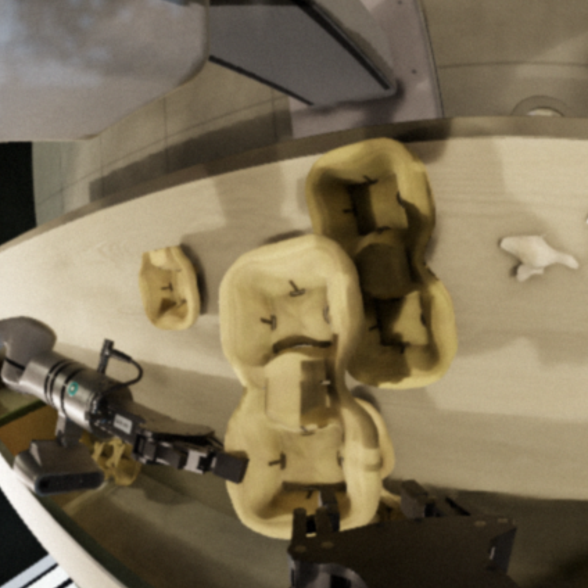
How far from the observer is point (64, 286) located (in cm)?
72.1

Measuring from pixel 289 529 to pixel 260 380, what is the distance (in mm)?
109

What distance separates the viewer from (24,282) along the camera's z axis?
87.7 centimetres

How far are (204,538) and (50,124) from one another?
65.8cm

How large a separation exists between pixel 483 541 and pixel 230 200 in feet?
1.388

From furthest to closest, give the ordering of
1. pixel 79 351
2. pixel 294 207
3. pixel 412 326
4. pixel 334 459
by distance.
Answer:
pixel 79 351
pixel 294 207
pixel 412 326
pixel 334 459

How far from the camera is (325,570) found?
0.092 m

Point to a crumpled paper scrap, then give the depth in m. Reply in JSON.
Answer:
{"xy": [531, 257], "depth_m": 0.266}

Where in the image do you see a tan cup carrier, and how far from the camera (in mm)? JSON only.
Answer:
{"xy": [376, 208], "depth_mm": 323}

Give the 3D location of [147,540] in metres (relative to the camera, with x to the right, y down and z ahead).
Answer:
(-0.277, 0.448, 0.523)

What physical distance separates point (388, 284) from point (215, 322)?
10.70 inches

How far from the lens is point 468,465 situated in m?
0.348

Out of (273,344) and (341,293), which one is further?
(273,344)

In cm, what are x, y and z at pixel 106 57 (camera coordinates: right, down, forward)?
(-12.2, -15.6, 18.0)

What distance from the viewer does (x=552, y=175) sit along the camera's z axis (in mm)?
257

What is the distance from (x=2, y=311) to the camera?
1095 mm

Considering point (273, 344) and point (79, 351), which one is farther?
point (79, 351)

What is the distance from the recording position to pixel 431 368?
296mm

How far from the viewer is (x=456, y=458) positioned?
35.4cm
